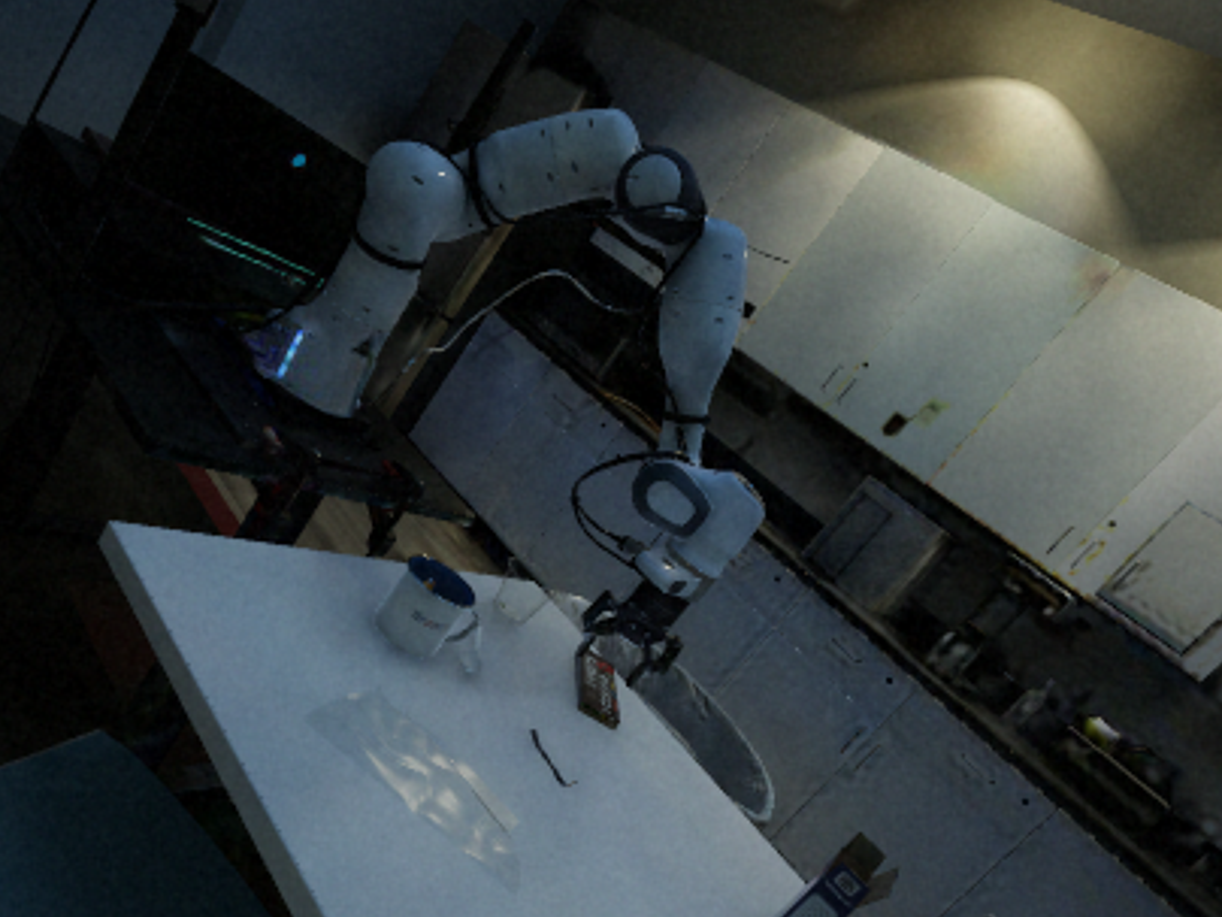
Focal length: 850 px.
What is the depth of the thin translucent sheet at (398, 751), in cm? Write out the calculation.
Actual size ≈ 23.6 cm
Opposite edges: (335, 699), (516, 850)
Apparent size = √((516 - 335)² + (850 - 699)²) = 236 px
Depth = focal length × actual size / apparent size = 850 × 23.6 / 236 = 85.0 cm
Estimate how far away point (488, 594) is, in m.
1.327
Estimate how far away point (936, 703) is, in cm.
247.4
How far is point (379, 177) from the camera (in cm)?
108.0
